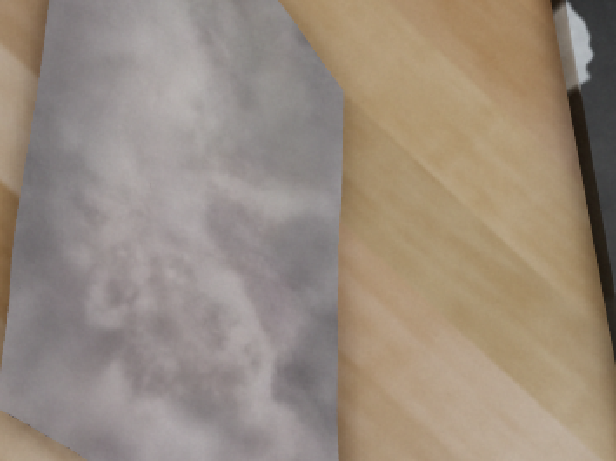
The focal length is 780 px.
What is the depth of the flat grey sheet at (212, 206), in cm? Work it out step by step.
Real size ≈ 8.0 cm
Edge pixels: (19, 205), (340, 207)
Size in pixels = √((340 - 19)² + (207 - 205)²) = 321 px
Distance from the camera = focal length × real size / size in pixels = 780 × 8.0 / 321 = 19.4 cm
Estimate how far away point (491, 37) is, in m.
0.211
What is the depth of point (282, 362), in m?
0.196
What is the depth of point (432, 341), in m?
0.209
